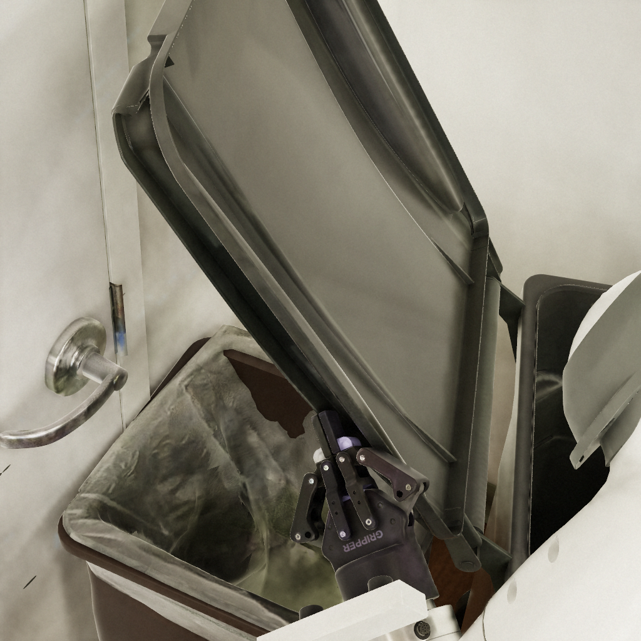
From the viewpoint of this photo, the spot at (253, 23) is 1083 mm away.
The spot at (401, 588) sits 904 mm from the camera.
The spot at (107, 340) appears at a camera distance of 1385 mm.
